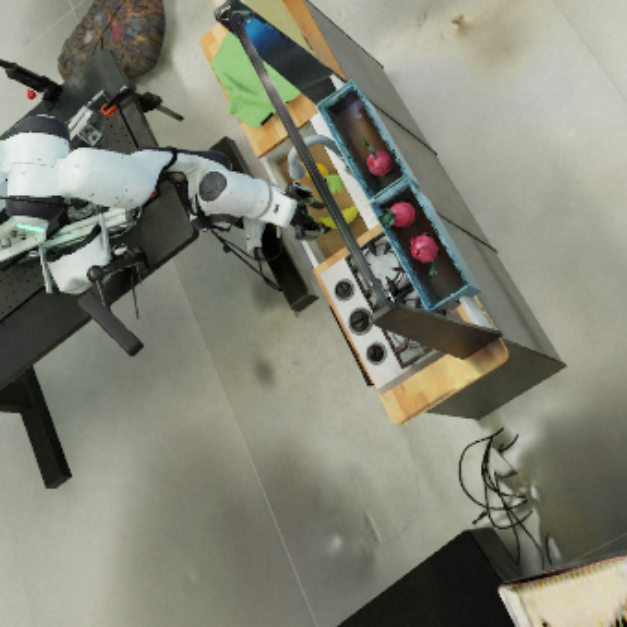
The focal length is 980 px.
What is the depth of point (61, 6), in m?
3.672
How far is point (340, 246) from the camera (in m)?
2.299
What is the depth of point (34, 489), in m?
3.139
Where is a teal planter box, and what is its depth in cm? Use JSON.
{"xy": [351, 120], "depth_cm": 215.5}
